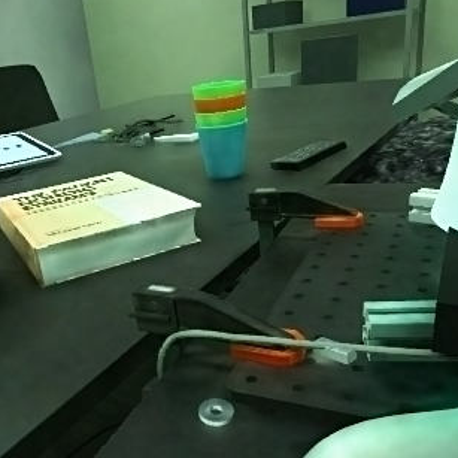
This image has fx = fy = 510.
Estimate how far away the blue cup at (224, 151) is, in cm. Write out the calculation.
Physical size: about 8.3 cm
Edge pixels: (221, 125), (228, 178)
Size in the image = sqrt((228 - 221)^2 + (178 - 125)^2) = 53 px
Distance from the camera = focal length * physical size / size in the image = 510 * 8.3 / 53 = 79.9 cm
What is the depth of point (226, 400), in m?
0.28
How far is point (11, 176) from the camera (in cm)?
103.2
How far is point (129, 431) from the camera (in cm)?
26.4
